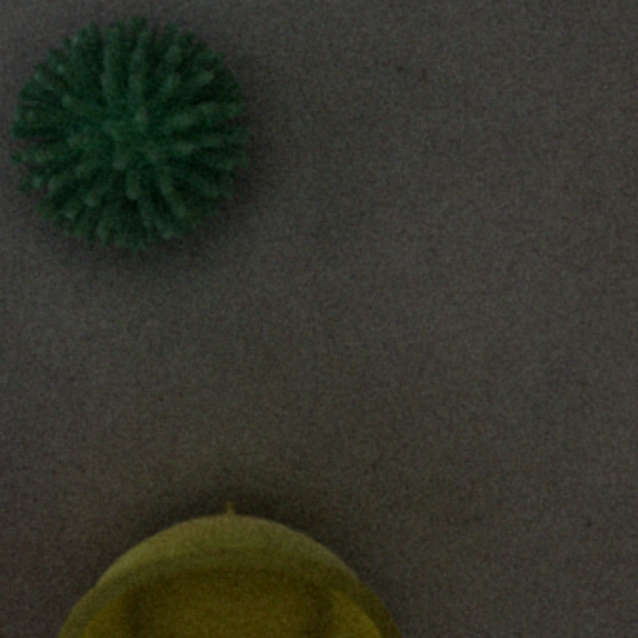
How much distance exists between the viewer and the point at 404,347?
107mm

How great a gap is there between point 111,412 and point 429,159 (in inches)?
3.31

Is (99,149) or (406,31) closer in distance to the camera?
(99,149)

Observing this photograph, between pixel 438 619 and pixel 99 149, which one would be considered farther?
pixel 438 619

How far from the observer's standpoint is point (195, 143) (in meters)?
0.07

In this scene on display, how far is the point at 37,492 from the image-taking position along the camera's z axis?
3.67 inches

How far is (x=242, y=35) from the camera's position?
0.10m

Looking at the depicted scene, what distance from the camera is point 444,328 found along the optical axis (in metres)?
0.11

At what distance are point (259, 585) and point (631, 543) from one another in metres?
0.10

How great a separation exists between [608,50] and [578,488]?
11.4 centimetres

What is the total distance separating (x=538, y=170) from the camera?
0.368 ft

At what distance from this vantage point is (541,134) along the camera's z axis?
11.2cm

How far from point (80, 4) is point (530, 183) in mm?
107

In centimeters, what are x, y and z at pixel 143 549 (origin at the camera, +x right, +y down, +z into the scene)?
(-2.7, 3.6, 7.3)

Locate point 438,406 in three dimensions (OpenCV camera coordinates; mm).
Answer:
(26, 18, 108)

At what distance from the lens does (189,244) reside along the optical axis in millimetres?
98
